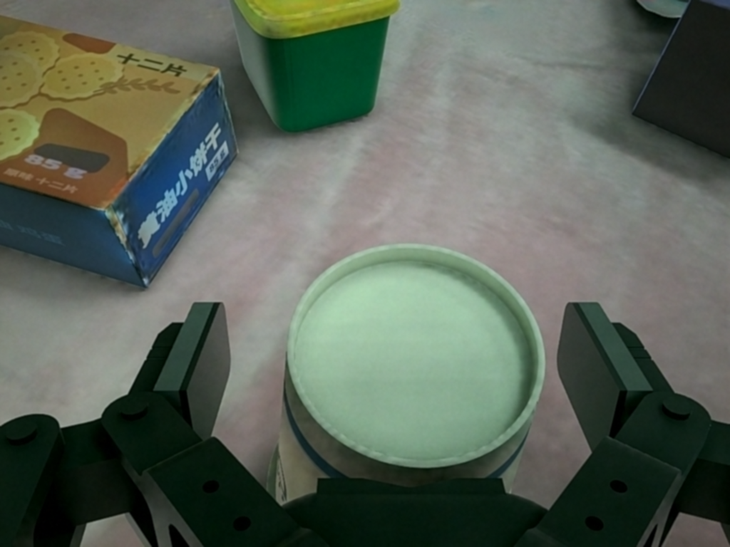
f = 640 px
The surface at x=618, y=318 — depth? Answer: 27.0 centimeters
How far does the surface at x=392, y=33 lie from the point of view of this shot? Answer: 39.1 centimeters
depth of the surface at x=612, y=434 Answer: 13.2 centimeters
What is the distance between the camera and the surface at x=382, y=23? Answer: 29.7 centimeters
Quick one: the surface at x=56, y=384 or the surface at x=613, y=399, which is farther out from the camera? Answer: the surface at x=56, y=384
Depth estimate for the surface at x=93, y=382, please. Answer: 24.4 centimeters
